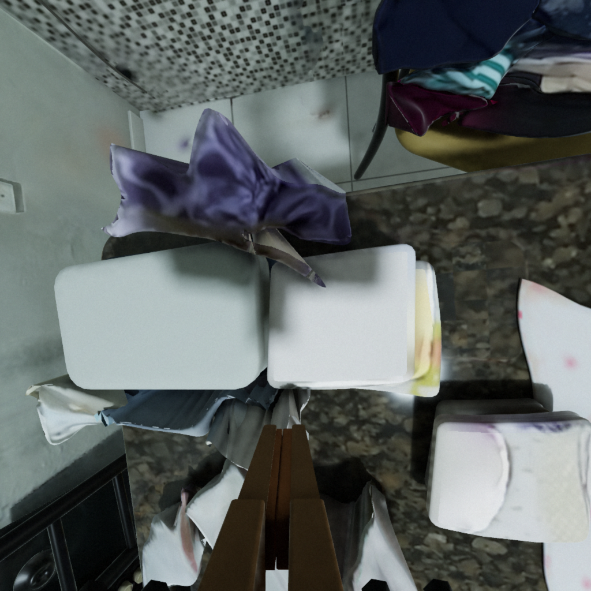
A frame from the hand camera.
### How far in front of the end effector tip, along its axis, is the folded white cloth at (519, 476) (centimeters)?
Approx. 10.6 centimeters.

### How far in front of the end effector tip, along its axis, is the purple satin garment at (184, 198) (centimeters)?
Approx. 7.2 centimeters.

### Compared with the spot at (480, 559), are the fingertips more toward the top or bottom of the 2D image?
Top.

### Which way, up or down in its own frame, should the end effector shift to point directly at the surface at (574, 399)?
Down.

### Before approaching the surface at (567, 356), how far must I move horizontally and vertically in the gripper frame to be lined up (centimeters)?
23.5 centimeters to the right, 1.1 centimeters down.

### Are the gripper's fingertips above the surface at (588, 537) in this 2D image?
Yes.

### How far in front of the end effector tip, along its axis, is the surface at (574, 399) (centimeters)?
Approx. 13.6 centimeters.

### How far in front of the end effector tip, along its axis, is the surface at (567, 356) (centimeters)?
Approx. 13.7 centimeters.

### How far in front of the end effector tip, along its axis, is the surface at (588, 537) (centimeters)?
Approx. 13.3 centimeters.

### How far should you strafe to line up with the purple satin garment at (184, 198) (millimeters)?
61 millimeters to the left.

